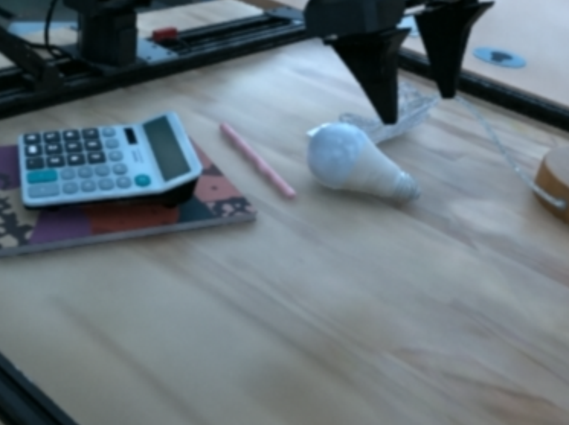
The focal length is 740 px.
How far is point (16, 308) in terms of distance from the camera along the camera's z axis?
471mm

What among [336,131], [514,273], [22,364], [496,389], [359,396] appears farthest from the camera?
[336,131]

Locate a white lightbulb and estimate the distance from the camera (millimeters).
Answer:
(350, 163), 653 millimeters

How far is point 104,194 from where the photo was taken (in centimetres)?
55.3

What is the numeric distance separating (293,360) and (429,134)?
0.428 m

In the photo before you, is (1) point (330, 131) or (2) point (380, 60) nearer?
(2) point (380, 60)

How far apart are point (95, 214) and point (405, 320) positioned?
0.244 meters

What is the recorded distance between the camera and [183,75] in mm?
871

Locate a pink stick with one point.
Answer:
(279, 185)

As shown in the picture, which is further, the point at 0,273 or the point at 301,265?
the point at 301,265

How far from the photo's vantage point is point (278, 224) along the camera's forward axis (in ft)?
2.030

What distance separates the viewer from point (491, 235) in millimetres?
666

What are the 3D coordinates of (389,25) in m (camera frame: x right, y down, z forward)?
(0.069, -0.124, 0.500)

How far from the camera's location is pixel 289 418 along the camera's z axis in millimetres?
436

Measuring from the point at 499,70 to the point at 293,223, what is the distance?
561 mm

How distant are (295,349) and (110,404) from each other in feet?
0.422

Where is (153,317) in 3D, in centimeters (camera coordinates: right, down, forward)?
(-8.7, 7.0, 48.9)

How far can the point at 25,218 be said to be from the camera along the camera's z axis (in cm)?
54.3

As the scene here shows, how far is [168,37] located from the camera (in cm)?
88.3
